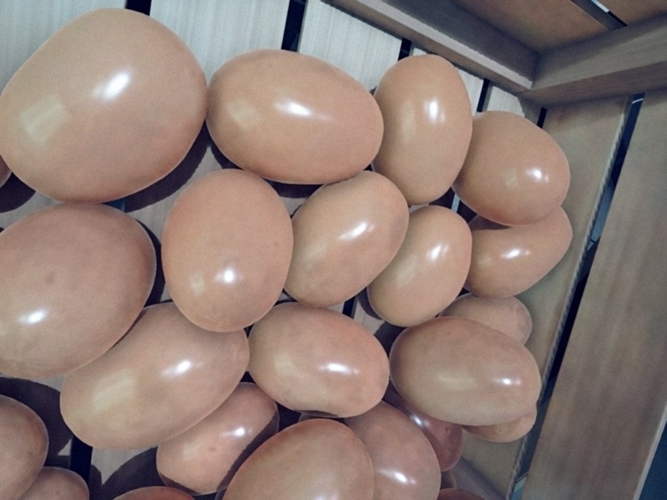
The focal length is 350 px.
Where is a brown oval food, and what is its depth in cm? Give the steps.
Location: (133, 90)
Edge pixels: (28, 185), (178, 36)
Apparent span = √((178 - 28)² + (185 - 36)²) = 211 px
Actual span ≈ 7.7 cm
Distance = focal length · actual span / apparent span = 350 · 7.7 / 211 = 12.8 cm
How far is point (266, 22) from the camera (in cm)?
18.5
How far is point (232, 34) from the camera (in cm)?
18.0
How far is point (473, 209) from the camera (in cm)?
21.8
